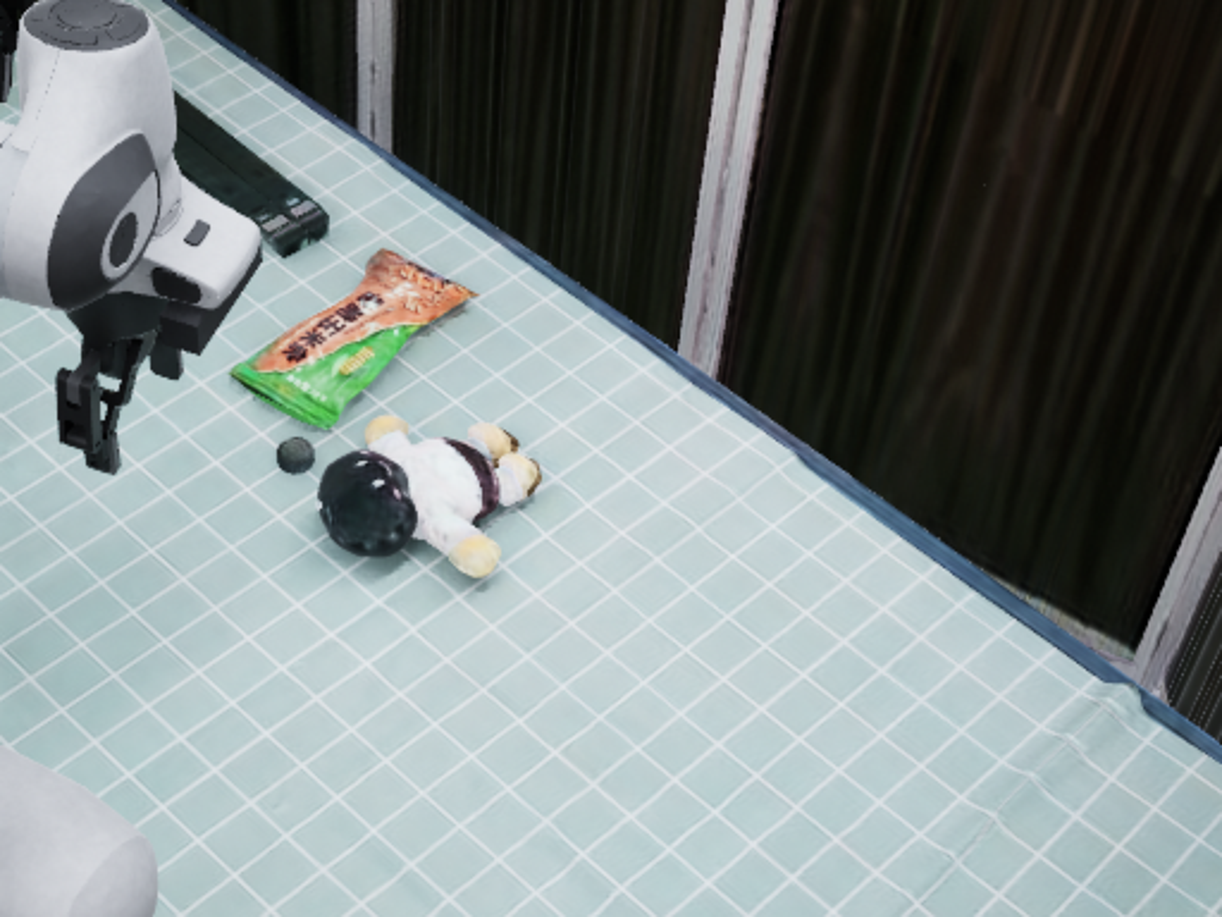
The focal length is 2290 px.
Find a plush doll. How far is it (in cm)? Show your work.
Position in the image: (483, 476)
Opposite edges: (324, 471), (510, 505)
Span in the image = √((510 - 324)² + (505 - 471)²) = 189 px
True span ≈ 15.7 cm
Depth = focal length · true span / span in the image = 2290 · 15.7 / 189 = 190.2 cm
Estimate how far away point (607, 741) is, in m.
1.69
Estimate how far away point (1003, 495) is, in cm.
253.2
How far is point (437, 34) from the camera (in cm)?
259.7
